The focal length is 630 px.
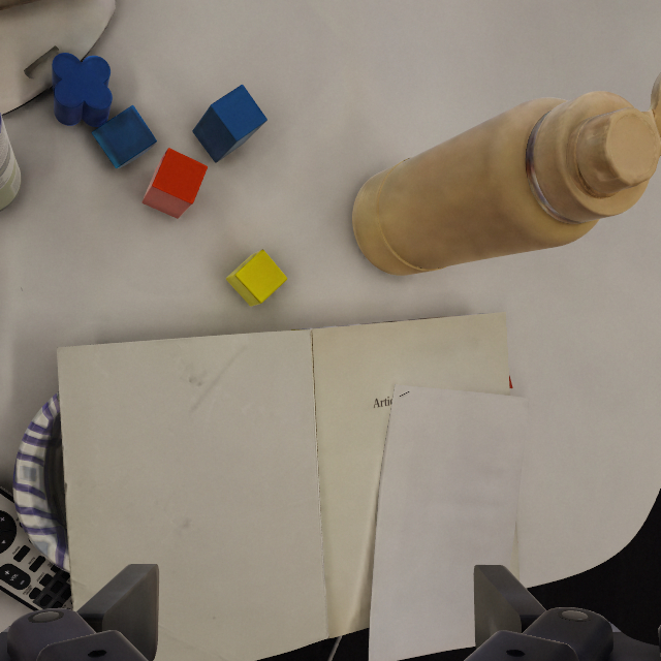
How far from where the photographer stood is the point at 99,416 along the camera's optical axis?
0.418 meters

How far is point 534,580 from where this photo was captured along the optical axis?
2.027 feet

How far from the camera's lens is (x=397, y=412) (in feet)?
1.659

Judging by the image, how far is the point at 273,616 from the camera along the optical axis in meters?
0.464

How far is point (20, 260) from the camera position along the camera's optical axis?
438 millimetres

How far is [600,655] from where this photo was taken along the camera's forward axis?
3.89 inches

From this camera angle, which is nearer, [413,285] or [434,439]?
[434,439]

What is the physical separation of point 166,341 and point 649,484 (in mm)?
544

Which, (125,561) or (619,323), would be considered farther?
(619,323)

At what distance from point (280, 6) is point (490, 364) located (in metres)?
0.346

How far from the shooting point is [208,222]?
490 millimetres

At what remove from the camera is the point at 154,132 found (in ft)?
1.556

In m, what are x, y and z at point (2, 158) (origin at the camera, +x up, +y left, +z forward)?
(0.094, 0.179, 0.343)

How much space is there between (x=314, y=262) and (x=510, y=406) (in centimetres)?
21.2

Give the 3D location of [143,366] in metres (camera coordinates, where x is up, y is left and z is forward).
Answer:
(-0.024, 0.127, 0.427)

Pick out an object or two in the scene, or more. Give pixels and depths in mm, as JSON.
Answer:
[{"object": "blue flower-shaped block", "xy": [73, 88], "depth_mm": 415}, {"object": "beige water bottle", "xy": [425, 203], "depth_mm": 433}, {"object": "red block", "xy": [166, 192], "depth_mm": 420}, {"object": "white paper sheet", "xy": [442, 497], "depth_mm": 524}, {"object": "small blue block", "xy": [120, 136], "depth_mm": 449}]

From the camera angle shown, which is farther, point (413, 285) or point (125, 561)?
point (413, 285)

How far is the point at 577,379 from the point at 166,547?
0.431 meters
